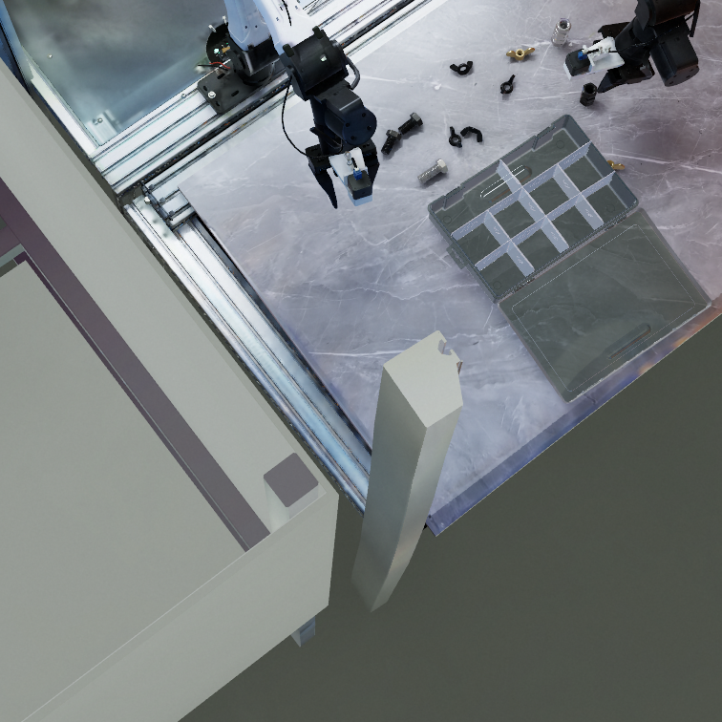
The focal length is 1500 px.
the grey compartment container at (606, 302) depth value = 8.2 ft.
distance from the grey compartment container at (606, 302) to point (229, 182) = 2.2 ft.
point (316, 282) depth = 8.2 ft.
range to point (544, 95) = 8.5 ft.
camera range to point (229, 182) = 8.3 ft.
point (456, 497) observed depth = 7.9 ft.
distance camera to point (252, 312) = 8.3 ft.
